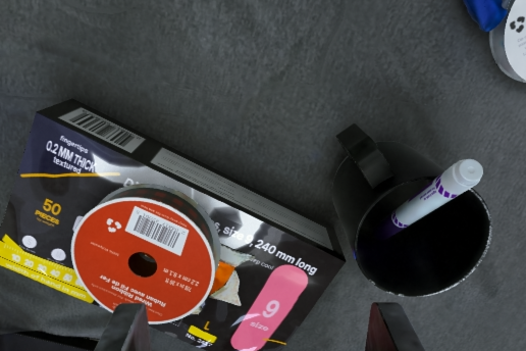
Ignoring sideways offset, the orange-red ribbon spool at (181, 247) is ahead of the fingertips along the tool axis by 147 mm.
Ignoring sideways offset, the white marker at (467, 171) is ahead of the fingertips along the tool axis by 97 mm.
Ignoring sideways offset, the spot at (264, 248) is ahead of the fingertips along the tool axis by 179 mm.
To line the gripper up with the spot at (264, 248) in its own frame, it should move 9 mm right and 79 mm down.
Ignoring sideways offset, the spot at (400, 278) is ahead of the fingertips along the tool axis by 147 mm.
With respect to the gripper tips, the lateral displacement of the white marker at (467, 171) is 102 mm right.
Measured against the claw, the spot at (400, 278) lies right.
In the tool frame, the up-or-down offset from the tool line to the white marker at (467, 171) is 10 mm up.
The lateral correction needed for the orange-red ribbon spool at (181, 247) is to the left.
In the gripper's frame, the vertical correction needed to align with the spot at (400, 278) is 84 mm down.
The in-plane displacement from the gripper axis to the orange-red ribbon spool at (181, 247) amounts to 47 mm left and 60 mm down.
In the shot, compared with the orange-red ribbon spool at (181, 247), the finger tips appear lower.
